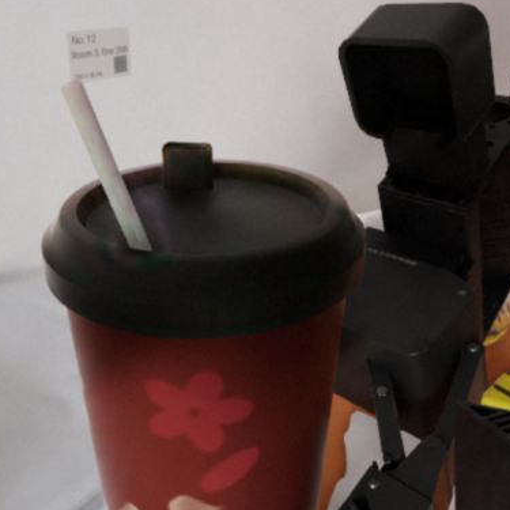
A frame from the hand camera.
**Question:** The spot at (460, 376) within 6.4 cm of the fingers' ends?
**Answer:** no

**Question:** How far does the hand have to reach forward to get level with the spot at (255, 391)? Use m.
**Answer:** 0.01 m

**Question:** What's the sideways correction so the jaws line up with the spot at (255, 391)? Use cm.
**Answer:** 1 cm to the right

